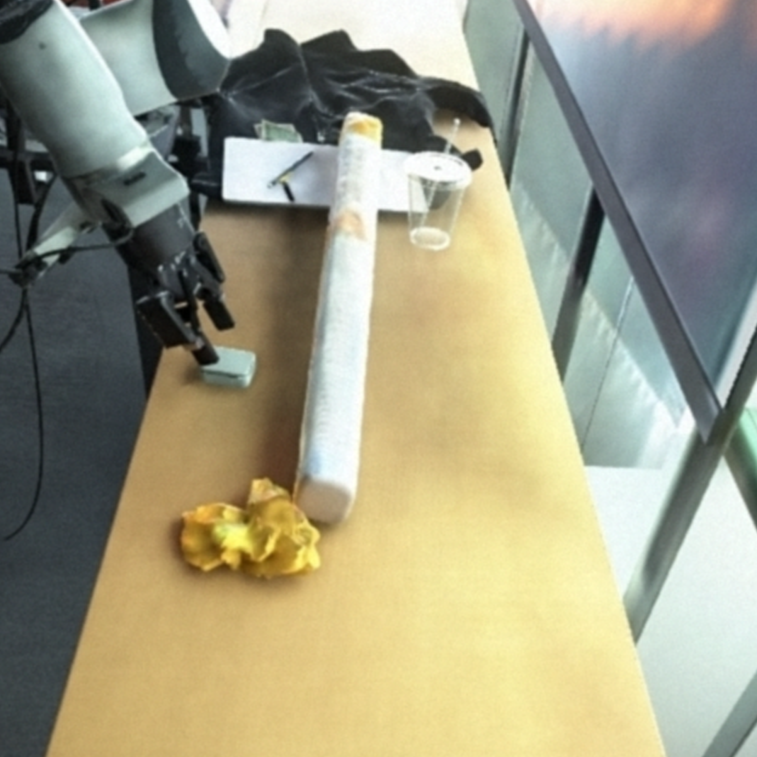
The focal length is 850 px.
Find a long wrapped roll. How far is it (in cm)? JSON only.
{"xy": [356, 187], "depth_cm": 114.8}
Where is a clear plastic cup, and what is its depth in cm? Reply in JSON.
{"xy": [436, 220], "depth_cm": 118.3}
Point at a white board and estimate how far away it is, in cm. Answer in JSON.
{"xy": [250, 172], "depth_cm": 125.5}
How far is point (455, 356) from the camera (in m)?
1.034
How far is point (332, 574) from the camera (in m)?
0.758
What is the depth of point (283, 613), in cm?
71.9
